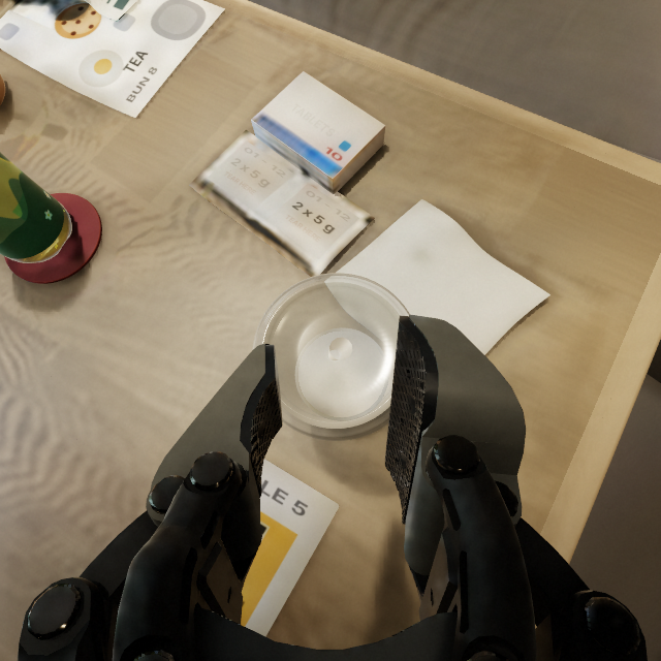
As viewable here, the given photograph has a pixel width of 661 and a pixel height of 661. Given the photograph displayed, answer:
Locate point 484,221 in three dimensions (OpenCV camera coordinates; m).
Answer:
(0.131, -0.093, 0.363)

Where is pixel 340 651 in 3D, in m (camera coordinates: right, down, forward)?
(0.001, 0.045, 0.060)

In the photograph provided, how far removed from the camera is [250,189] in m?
0.38

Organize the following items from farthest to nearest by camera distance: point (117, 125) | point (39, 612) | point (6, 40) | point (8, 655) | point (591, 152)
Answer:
point (6, 40), point (117, 125), point (591, 152), point (8, 655), point (39, 612)

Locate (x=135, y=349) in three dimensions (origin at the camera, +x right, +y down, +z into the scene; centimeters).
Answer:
(-16.0, 1.6, 35.0)

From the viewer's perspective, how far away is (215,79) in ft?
1.39

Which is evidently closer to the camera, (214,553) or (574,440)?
(214,553)

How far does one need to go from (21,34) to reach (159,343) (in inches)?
15.43

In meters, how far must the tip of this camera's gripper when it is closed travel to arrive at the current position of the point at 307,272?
0.23

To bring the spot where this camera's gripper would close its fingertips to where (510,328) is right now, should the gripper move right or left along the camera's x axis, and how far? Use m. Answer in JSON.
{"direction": "right", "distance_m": 0.140}

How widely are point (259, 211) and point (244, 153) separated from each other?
0.07 meters

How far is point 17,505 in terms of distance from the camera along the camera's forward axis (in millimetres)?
322

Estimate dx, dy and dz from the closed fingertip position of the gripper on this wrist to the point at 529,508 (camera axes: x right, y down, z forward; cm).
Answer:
(13.8, 11.9, 16.8)

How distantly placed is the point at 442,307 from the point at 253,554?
27.2 centimetres

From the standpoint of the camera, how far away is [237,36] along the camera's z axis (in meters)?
0.44

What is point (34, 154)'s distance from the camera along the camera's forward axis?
413mm

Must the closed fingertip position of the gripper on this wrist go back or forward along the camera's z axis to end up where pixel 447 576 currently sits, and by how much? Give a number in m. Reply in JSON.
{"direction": "back", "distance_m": 0.064}

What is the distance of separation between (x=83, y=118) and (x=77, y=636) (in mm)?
483

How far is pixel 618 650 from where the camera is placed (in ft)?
0.21

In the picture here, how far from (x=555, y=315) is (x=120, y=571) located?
13.41 inches

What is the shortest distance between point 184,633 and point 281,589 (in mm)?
273

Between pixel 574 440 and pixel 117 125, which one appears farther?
pixel 117 125

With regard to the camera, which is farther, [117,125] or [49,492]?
[117,125]

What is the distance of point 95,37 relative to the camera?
44.8 centimetres

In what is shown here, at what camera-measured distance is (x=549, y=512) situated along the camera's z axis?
0.977ft

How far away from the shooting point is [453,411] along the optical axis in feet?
0.27

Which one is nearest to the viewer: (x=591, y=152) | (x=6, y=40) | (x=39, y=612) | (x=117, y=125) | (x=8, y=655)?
(x=39, y=612)
